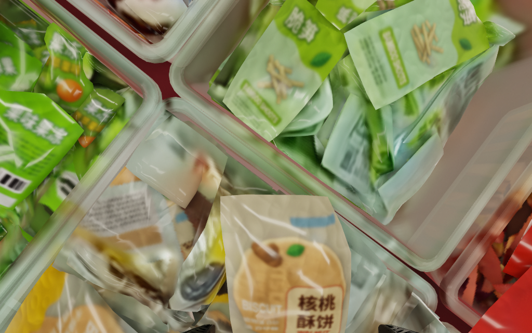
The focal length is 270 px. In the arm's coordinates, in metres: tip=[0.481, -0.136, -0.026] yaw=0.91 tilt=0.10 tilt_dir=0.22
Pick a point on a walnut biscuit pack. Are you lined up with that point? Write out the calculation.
Walnut biscuit pack: at (267, 256)
Spot straight below the gripper: (289, 300)
Error right in the image ~ -0.015 m
Error up in the image ~ 0.032 m
Image right, in the arm's axes = (cos(yaw), sin(yaw)) = (cos(0.91), sin(0.91)) = (0.614, 0.790)
Image up, in the arm's axes = (-sin(yaw), cos(yaw)) = (-0.790, 0.614)
Move = error right * image right + error up * image up = -0.015 * (0.614, 0.790) + 0.032 * (-0.790, 0.614) = (-0.034, 0.008) m
Target = tip + move = (0.481, -0.136) + (-0.034, 0.008) = (0.447, -0.128) m
Length of the move = sqrt((-0.034)**2 + 0.008**2) = 0.035 m
Lined up (within 0.02 m)? 0.035 >= 0.02, so no
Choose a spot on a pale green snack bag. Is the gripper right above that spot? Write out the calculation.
Pale green snack bag: at (387, 38)
Spot straight below the gripper: (289, 300)
Error right in the image ~ 0.100 m
Error up in the image ~ 0.208 m
Image right, in the arm's axes = (cos(yaw), sin(yaw)) = (cos(0.91), sin(0.91)) = (0.614, 0.790)
Image up, in the arm's axes = (-sin(yaw), cos(yaw)) = (-0.790, 0.614)
Move = error right * image right + error up * image up = 0.100 * (0.614, 0.790) + 0.208 * (-0.790, 0.614) = (-0.103, 0.207) m
Target = tip + move = (0.481, -0.136) + (-0.103, 0.207) = (0.378, 0.071) m
Length of the move = sqrt((-0.103)**2 + 0.207**2) = 0.231 m
Lined up (within 0.02 m)? 0.231 >= 0.02, so no
